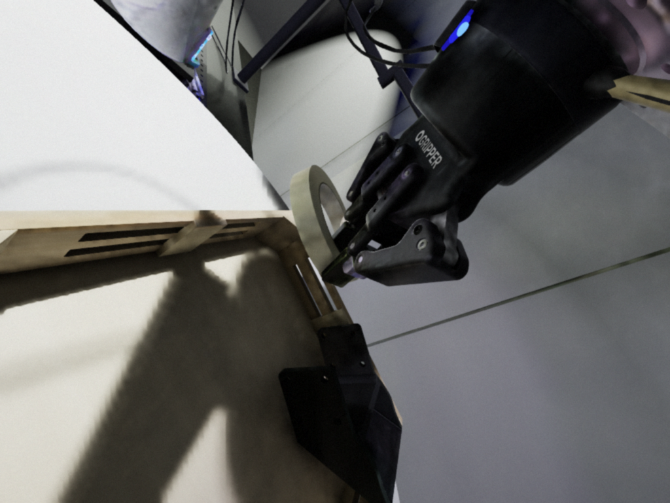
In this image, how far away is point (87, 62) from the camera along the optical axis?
223 mm

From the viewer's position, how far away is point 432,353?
685 millimetres

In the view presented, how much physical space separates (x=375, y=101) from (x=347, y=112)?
0.24 meters

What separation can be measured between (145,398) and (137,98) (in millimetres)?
276

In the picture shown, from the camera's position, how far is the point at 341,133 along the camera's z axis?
172.4 cm

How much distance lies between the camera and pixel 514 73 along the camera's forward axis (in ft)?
0.30

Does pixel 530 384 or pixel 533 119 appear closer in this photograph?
pixel 533 119

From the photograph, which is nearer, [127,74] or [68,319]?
[68,319]

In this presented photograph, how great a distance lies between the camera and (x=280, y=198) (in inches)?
16.20

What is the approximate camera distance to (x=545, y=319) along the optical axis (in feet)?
1.91

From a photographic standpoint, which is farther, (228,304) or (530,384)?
(530,384)

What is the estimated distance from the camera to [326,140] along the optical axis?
1.80 meters

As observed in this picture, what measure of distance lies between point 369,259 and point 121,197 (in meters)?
0.20

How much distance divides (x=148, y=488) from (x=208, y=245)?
0.17m

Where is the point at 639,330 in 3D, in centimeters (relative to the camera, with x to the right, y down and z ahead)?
(59.8, 15.5, 49.1)

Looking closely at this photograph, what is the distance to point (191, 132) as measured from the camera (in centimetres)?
29.8

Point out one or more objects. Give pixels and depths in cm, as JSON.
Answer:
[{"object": "cream tape roll", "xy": [306, 186], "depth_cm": 19.1}, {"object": "black bracket", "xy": [333, 416], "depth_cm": 21.0}]

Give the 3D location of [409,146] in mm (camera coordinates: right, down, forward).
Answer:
(44, -63, 149)
